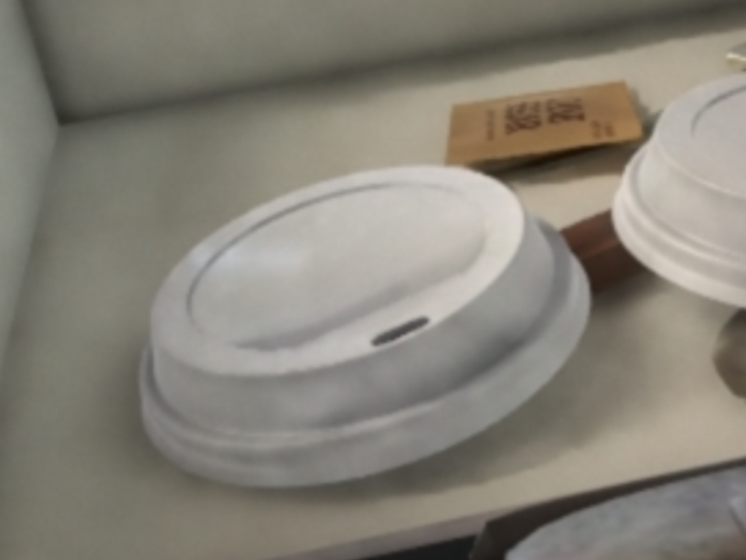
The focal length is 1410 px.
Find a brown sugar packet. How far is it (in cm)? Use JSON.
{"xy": [486, 122], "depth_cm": 37.9}
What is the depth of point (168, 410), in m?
0.265
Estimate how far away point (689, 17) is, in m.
0.447
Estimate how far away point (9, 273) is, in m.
0.333
